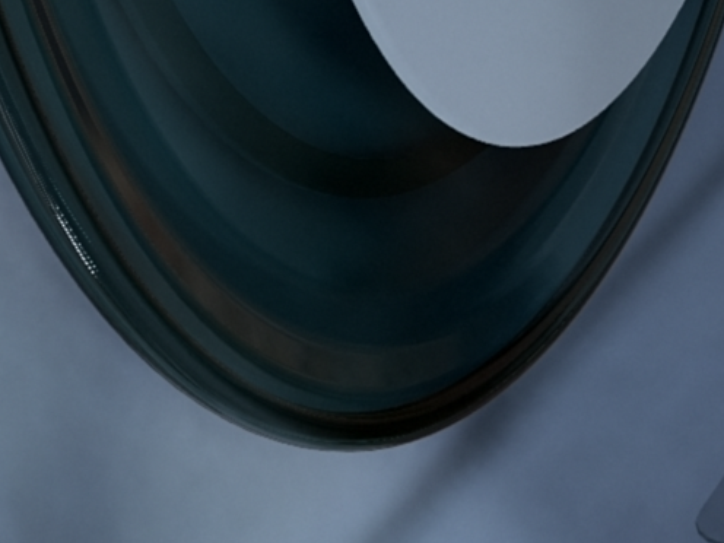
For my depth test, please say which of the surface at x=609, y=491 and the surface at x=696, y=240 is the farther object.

The surface at x=696, y=240.

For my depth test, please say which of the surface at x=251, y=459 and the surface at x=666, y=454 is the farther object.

The surface at x=666, y=454.

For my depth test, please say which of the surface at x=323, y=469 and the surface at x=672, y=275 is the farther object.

The surface at x=672, y=275.

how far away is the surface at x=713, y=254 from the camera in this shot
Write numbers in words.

Thirty-three centimetres.

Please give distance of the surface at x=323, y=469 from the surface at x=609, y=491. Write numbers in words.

Five centimetres.

